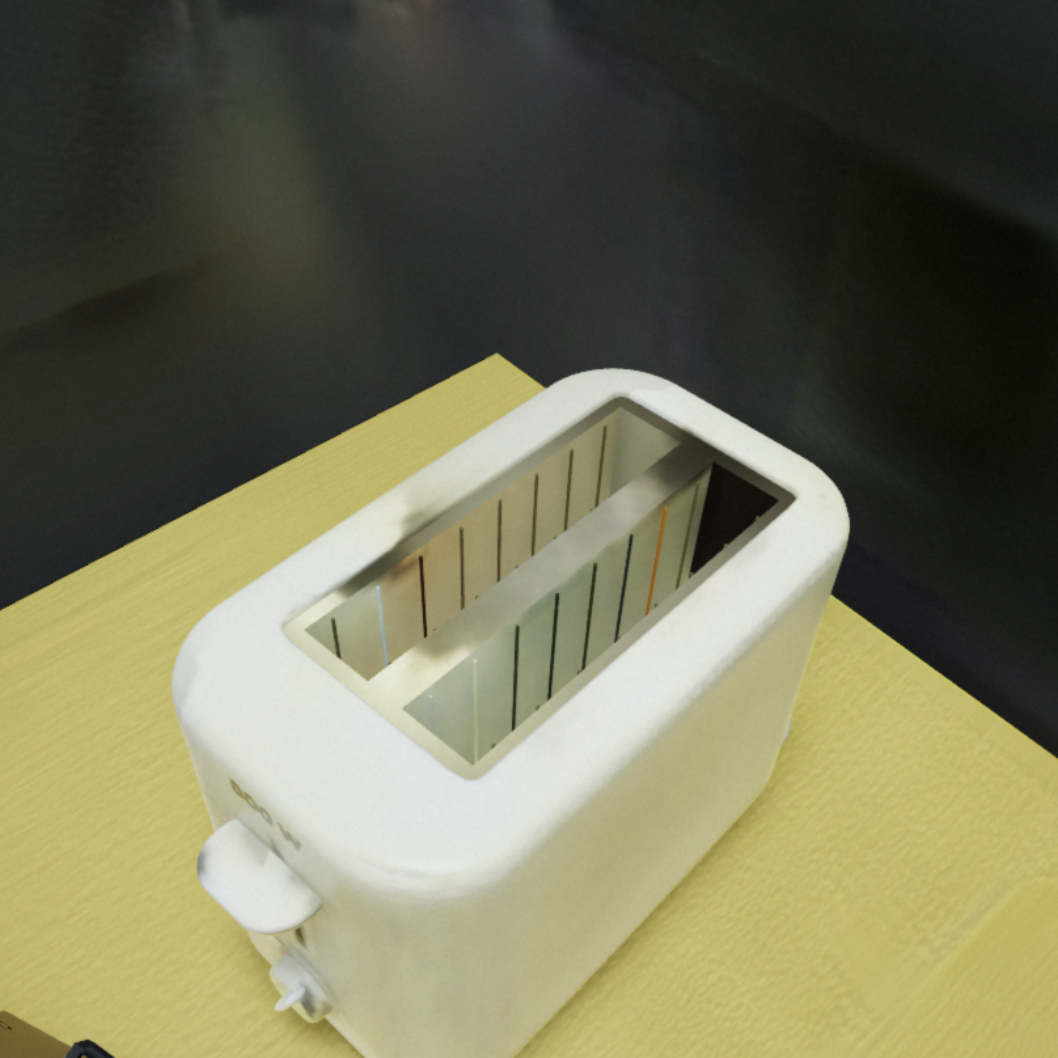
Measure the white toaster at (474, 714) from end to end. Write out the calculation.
True size ≈ 23.9 cm
Opposite edges: (255, 945), (750, 427)
Size in the image = √((750 - 255)² + (945 - 427)²) = 716 px
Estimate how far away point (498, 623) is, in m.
0.34
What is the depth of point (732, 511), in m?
0.40
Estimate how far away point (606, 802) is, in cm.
31.9
